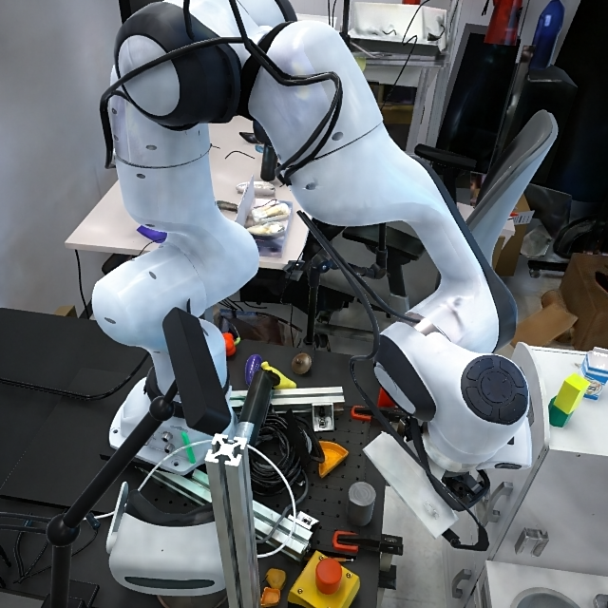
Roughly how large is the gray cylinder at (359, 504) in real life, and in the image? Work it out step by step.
Physical span ≈ 7.5 cm
Opposite edges: (355, 526), (364, 482)
Span in the image = √((364 - 355)² + (526 - 482)²) = 45 px
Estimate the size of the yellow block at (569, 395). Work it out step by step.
Physical span ≈ 6.6 cm
Opposite edges: (562, 410), (580, 376)
Span in the image = √((580 - 562)² + (410 - 376)²) = 38 px
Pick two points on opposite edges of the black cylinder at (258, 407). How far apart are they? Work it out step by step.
Physical span ≈ 4.6 cm
Opposite edges: (244, 402), (267, 410)
Span in the image = √((267 - 244)² + (410 - 402)²) = 24 px
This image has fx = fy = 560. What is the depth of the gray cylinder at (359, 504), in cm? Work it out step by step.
Distance from the camera = focal length × physical span / span in the image = 560 × 7.5 / 45 = 93.3 cm
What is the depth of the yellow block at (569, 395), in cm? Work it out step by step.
Distance from the camera = focal length × physical span / span in the image = 560 × 6.6 / 38 = 97.3 cm
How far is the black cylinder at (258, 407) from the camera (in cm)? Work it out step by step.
Distance from the camera = focal length × physical span / span in the image = 560 × 4.6 / 24 = 107.3 cm
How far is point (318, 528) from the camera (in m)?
0.91
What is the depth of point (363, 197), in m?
0.52
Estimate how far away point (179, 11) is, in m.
0.47
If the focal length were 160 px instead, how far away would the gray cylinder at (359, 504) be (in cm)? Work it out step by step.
Distance from the camera = focal length × physical span / span in the image = 160 × 7.5 / 45 = 26.7 cm
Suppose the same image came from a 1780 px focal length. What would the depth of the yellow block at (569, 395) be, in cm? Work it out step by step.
Distance from the camera = focal length × physical span / span in the image = 1780 × 6.6 / 38 = 309.2 cm
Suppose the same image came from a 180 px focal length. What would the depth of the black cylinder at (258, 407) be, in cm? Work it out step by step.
Distance from the camera = focal length × physical span / span in the image = 180 × 4.6 / 24 = 34.5 cm
